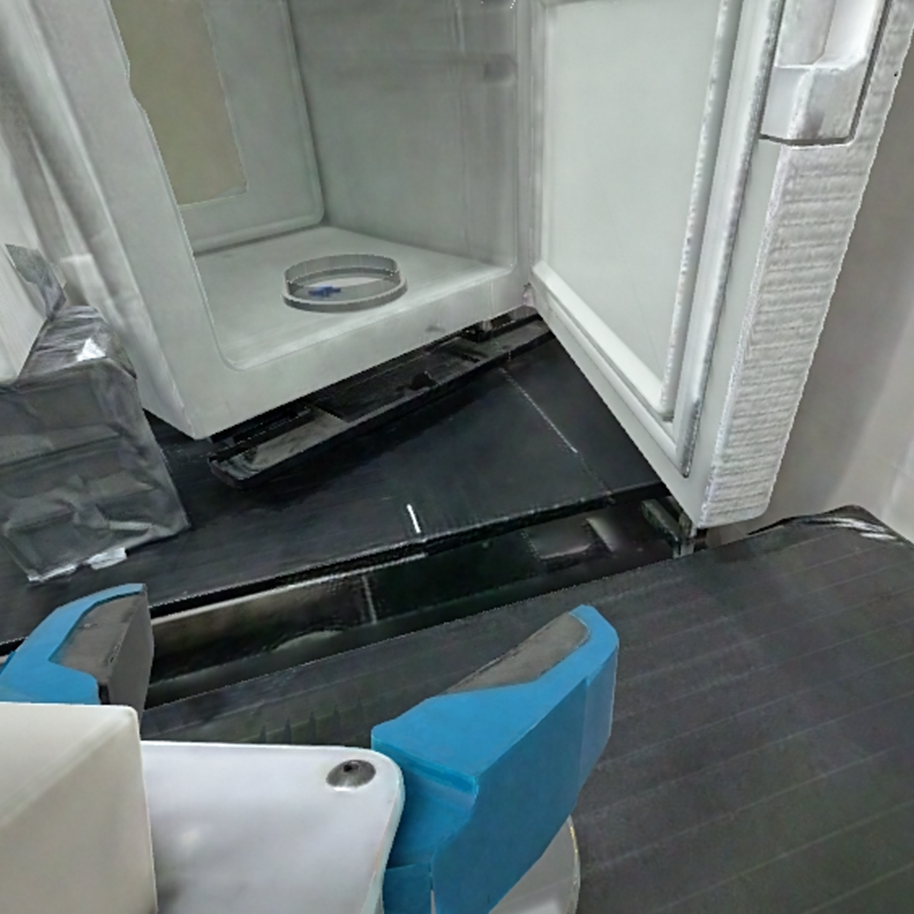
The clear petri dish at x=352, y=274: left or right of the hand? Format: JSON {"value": "left"}
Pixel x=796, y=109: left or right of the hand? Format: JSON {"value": "right"}
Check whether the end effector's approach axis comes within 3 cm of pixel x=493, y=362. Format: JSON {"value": false}
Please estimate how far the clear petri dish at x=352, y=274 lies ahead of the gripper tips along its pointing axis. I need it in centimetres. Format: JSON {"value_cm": 35.4}
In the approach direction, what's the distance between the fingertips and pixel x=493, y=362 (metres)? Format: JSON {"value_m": 0.331}
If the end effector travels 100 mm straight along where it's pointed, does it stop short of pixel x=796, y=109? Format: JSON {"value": false}
